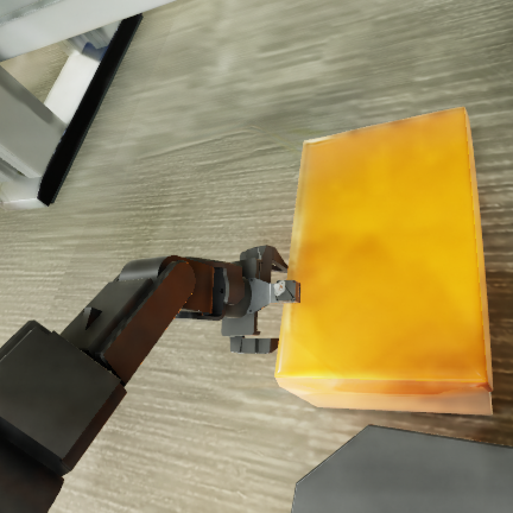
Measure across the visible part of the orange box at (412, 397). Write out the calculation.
True span ≈ 25.2 cm
Opposite edges: (288, 391), (491, 401)
Span in pixels = sqrt((491 - 288)^2 + (401 - 391)^2) = 203 px
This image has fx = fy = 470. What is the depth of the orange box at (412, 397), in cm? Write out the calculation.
Depth = focal length * true span / span in pixels = 470 * 25.2 / 203 = 58.3 cm
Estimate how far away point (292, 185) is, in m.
0.964
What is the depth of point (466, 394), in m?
0.522
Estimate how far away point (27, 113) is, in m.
1.265
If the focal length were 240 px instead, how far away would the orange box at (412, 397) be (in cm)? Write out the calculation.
Depth = focal length * true span / span in pixels = 240 * 25.2 / 203 = 29.8 cm
